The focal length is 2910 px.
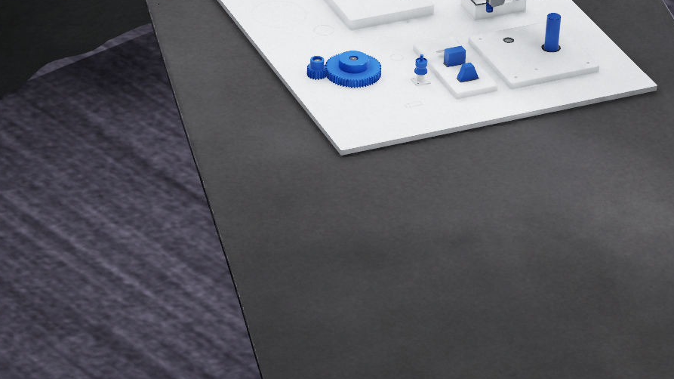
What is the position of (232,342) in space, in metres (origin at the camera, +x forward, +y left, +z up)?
(4.075, 0.147, -0.214)

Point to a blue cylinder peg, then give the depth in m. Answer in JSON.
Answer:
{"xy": [550, 41], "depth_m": 3.257}

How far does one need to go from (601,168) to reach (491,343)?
348mm

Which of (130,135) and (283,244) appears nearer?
(283,244)

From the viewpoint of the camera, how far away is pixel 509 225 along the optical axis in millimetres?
2993

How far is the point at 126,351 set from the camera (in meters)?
4.050

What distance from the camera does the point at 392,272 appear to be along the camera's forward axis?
2914 millimetres

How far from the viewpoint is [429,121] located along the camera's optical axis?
3.145m

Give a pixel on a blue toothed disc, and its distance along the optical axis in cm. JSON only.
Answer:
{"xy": [355, 73], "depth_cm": 320.6}

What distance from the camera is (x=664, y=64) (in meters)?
3.279

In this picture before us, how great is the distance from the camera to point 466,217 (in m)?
3.002

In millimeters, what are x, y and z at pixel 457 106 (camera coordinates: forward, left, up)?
(3172, -132, 90)

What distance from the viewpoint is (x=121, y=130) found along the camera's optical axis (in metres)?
4.537

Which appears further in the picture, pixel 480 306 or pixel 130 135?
pixel 130 135

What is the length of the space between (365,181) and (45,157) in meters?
1.490

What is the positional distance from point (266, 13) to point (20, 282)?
986 millimetres

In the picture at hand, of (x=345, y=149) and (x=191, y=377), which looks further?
(x=191, y=377)

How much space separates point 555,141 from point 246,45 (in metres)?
0.388

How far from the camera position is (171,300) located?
415.5 cm
